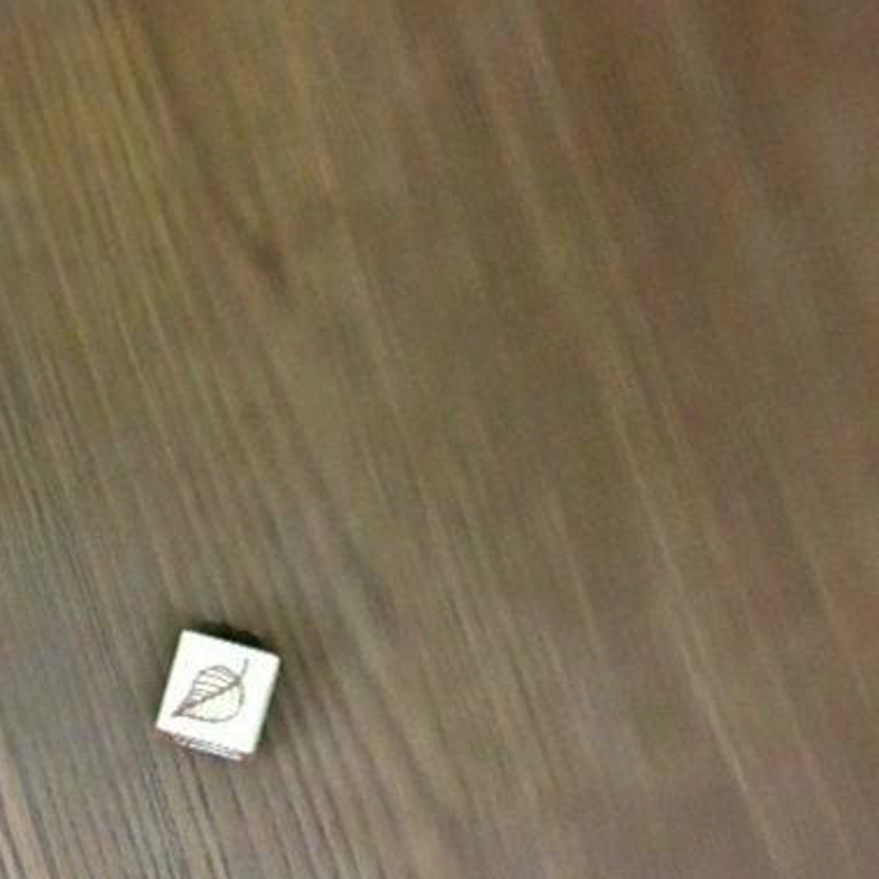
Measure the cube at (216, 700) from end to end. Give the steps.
Actual size ~ 3.4 cm
Edge pixels: (202, 751), (232, 645)
Size in the image = sqrt((232 - 202)**2 + (751 - 645)**2) = 110 px
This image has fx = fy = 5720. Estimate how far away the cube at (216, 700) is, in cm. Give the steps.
Depth = focal length * actual size / size in the image = 5720 * 3.4 / 110 = 176.8 cm
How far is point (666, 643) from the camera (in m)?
1.706
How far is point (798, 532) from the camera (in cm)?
171.0
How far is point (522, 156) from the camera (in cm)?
172.5
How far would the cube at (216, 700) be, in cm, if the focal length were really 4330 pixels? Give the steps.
Depth = focal length * actual size / size in the image = 4330 * 3.4 / 110 = 133.8 cm
